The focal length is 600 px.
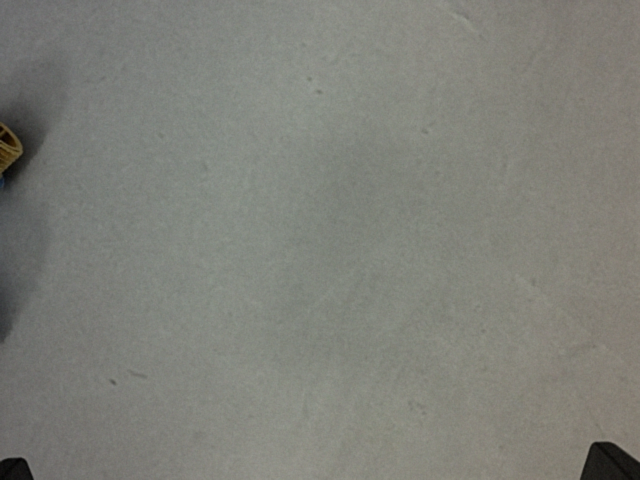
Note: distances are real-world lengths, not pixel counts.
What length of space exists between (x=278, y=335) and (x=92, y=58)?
0.410 feet

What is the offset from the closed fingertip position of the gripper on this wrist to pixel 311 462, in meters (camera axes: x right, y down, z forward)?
(-0.001, 0.039, 0.109)

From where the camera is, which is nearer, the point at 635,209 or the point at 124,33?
the point at 635,209

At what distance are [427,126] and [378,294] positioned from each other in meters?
0.060

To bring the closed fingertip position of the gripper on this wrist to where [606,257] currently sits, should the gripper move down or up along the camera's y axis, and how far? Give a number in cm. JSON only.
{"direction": "up", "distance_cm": 3.2}

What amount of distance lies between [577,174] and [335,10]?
101 mm

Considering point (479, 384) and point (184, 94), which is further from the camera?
point (184, 94)

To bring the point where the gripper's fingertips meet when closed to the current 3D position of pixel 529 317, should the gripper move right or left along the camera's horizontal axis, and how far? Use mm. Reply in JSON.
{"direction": "right", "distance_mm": 71}

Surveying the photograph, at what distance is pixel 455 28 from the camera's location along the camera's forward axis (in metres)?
0.208

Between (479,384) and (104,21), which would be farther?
(104,21)

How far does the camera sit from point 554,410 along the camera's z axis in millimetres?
196

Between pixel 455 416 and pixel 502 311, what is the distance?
3.8cm

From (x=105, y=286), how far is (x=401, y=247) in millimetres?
108

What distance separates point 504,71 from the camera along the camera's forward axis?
0.671 feet

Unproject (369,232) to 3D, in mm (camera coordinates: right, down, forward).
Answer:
(17, -3, 207)

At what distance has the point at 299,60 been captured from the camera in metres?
0.214

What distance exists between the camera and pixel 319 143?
21.2cm

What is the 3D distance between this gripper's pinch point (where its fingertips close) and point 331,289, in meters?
0.114

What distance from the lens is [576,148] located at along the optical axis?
20.0cm

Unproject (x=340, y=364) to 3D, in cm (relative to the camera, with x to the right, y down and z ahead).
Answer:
(0.7, 4.3, 20.6)

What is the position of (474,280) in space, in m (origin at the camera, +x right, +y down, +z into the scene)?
(0.052, 0.014, 0.202)

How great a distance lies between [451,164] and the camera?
0.205 m

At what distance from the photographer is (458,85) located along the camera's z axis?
0.206 metres

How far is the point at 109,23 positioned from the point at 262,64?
0.203 ft

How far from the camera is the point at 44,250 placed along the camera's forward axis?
0.732 ft
